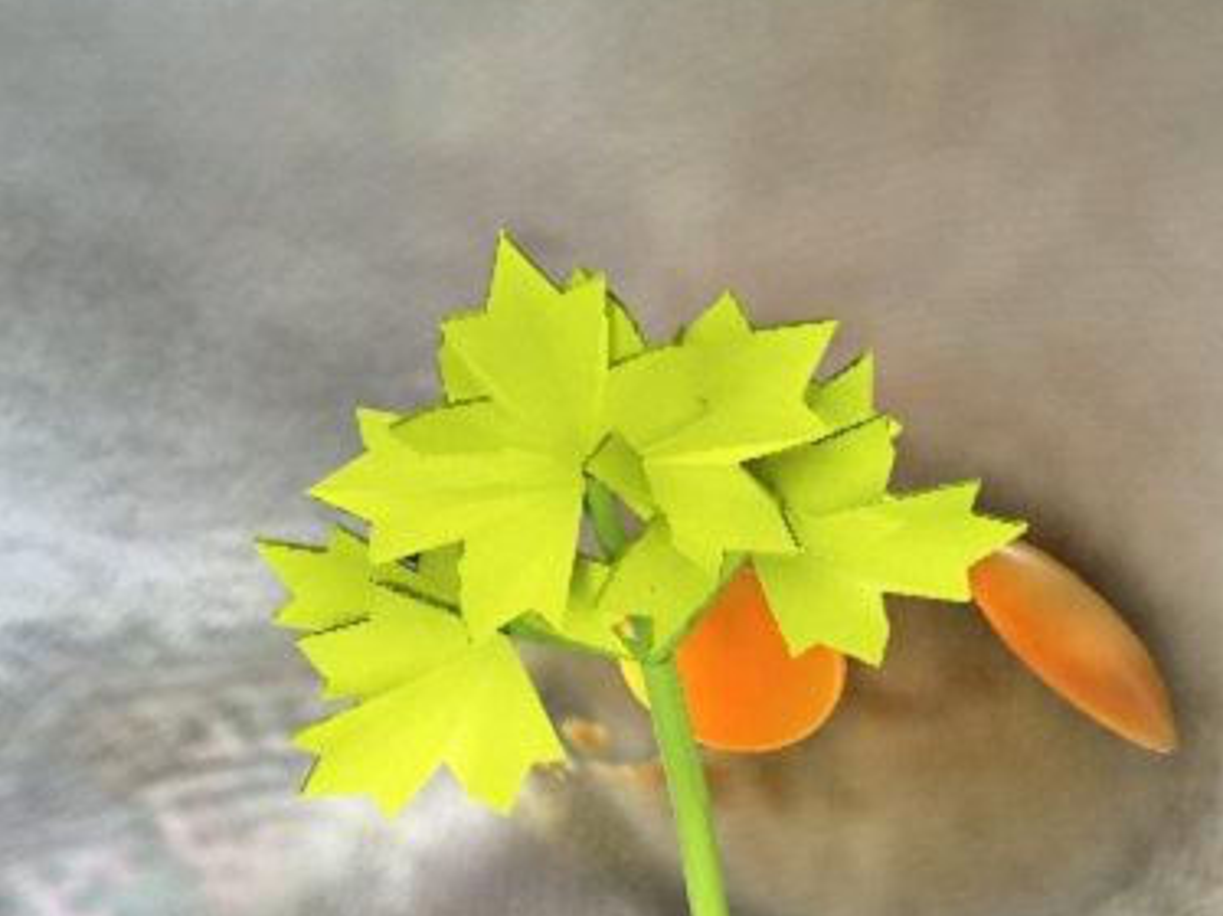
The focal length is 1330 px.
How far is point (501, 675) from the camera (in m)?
0.077
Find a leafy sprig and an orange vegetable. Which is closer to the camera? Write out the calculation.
Leafy sprig: pixel (547, 407), depth ≈ 6.5 cm
Orange vegetable: pixel (1061, 642), depth ≈ 15.0 cm
Depths: 6.5 < 15.0
Closer: leafy sprig
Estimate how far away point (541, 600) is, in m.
0.065
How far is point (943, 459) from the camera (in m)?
0.144
